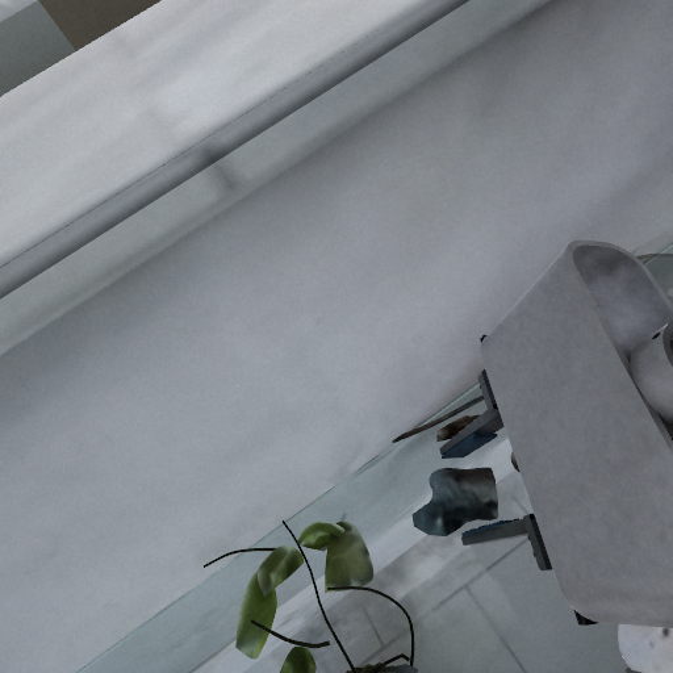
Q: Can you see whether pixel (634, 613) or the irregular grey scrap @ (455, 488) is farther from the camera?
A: The irregular grey scrap @ (455, 488) is further.
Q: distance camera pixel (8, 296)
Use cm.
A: Roughly 10.3 centimeters.
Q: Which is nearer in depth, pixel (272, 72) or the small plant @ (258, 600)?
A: Pixel (272, 72) sits closer.
